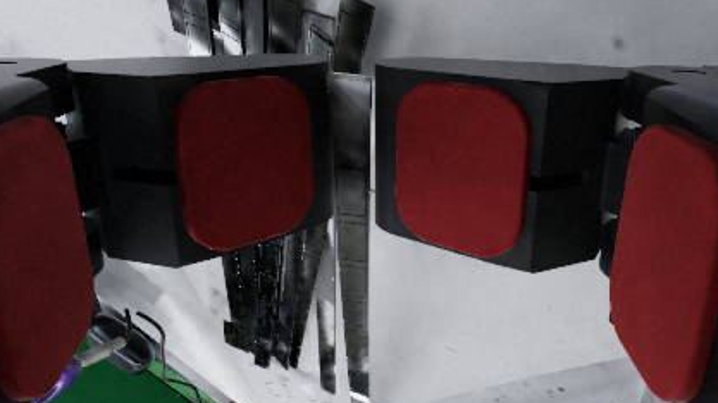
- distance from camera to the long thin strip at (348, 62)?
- 173 mm
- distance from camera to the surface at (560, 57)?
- 146 mm
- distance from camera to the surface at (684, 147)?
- 66 mm
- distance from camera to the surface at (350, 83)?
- 127 mm
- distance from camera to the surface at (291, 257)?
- 263 mm
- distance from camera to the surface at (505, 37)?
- 150 mm
